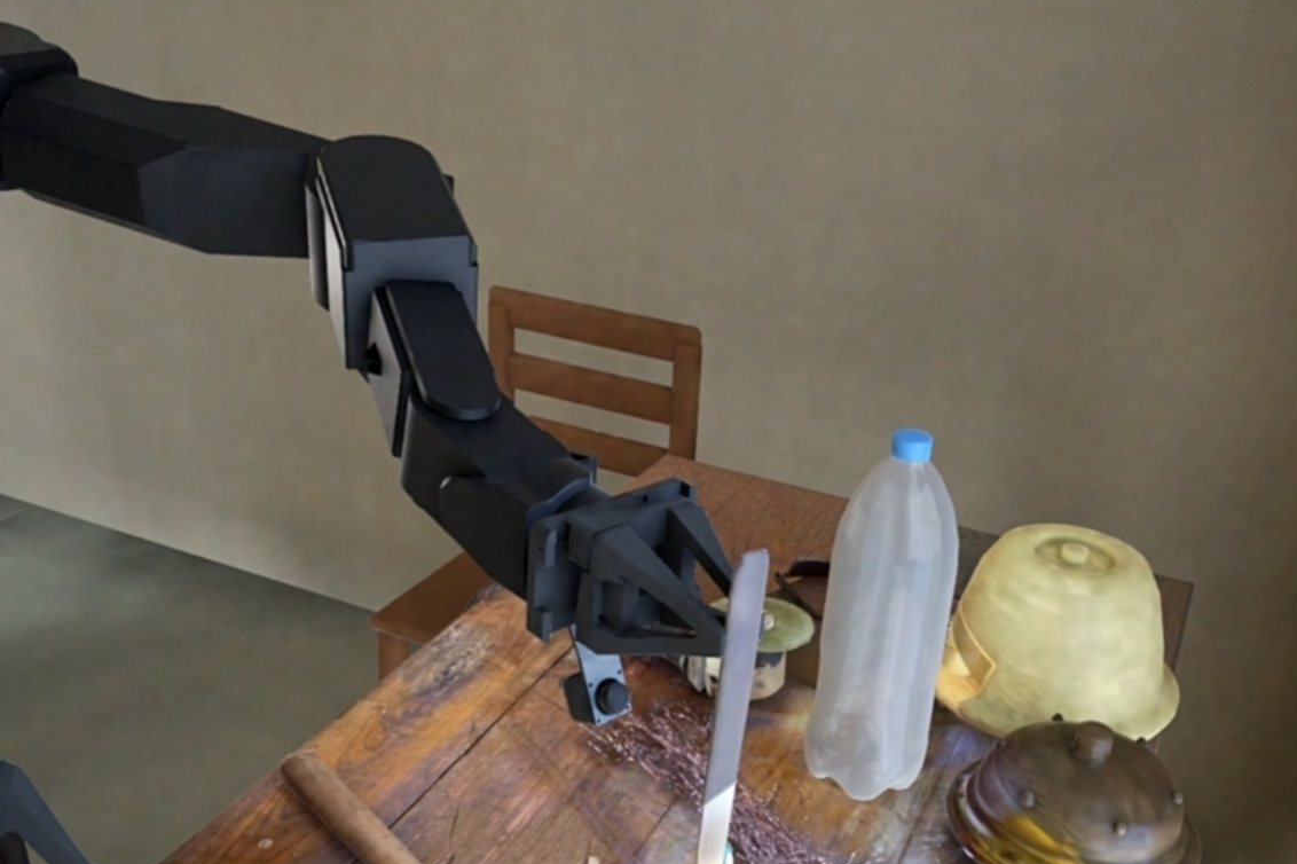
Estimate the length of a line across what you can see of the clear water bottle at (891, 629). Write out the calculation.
True size ≈ 10.2 cm
Endpoints: (822, 619), (945, 637)
Size in pixels = √((945 − 822)² + (637 − 619)²) = 124 px
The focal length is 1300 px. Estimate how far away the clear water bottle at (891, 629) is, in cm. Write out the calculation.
Depth = focal length × true size / size in pixels = 1300 × 10.2 / 124 = 106.9 cm
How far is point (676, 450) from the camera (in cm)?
195.9
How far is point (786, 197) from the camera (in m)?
2.099
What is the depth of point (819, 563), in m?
1.300
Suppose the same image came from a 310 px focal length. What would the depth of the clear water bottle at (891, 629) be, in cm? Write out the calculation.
Depth = focal length × true size / size in pixels = 310 × 10.2 / 124 = 25.5 cm
